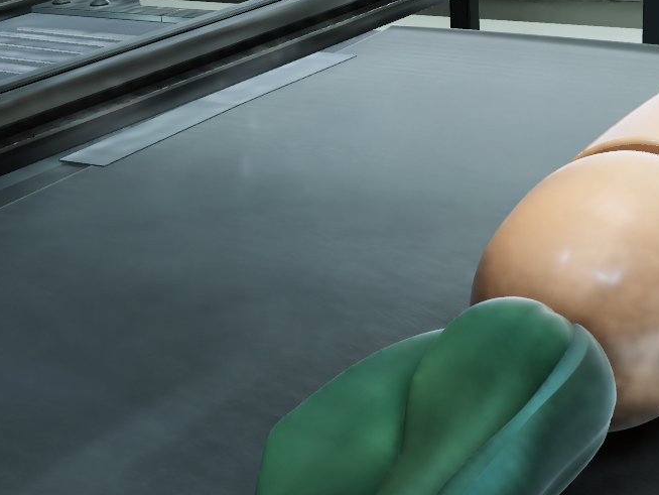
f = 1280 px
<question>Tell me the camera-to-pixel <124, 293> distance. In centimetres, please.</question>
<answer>It's 26.5 cm away.</answer>
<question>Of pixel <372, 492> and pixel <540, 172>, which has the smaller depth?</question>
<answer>That would be pixel <372, 492>.</answer>
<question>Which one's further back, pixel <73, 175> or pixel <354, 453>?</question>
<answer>Pixel <73, 175> lies farther out.</answer>
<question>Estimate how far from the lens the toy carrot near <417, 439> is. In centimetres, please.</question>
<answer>Close to 15.2 cm.</answer>
